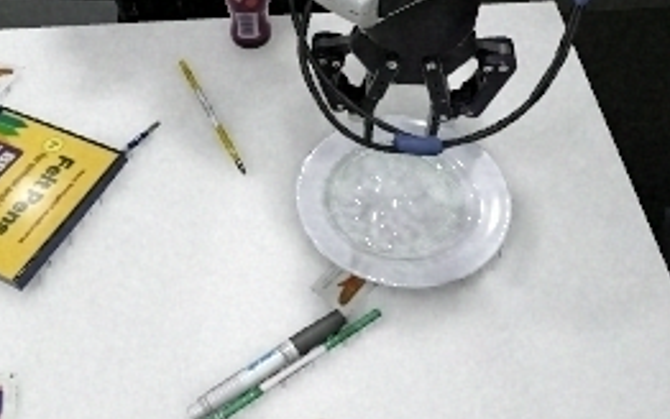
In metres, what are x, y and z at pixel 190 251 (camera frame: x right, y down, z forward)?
(-0.128, 0.037, 0.560)

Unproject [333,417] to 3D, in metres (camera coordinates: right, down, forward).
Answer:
(-0.003, 0.151, 0.487)

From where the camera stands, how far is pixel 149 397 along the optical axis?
48.9cm

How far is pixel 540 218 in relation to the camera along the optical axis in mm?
588

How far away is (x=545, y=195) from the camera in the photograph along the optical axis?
602 mm

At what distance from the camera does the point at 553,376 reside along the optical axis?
1.678 ft

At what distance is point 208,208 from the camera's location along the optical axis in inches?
23.04

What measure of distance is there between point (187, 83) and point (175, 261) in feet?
0.723

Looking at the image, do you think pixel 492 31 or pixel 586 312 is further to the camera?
pixel 492 31

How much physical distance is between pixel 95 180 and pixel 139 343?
16.6cm

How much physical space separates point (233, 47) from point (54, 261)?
310 millimetres

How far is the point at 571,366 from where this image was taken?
20.32 inches

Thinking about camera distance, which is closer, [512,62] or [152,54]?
[512,62]

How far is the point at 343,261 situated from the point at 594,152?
0.267 metres

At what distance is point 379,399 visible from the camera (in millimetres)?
496

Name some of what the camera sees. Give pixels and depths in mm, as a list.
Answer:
- pepper packet (336, 282): 544 mm
- clear glass dish (359, 203): 558 mm

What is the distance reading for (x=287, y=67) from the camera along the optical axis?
2.260 feet

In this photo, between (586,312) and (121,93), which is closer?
(586,312)
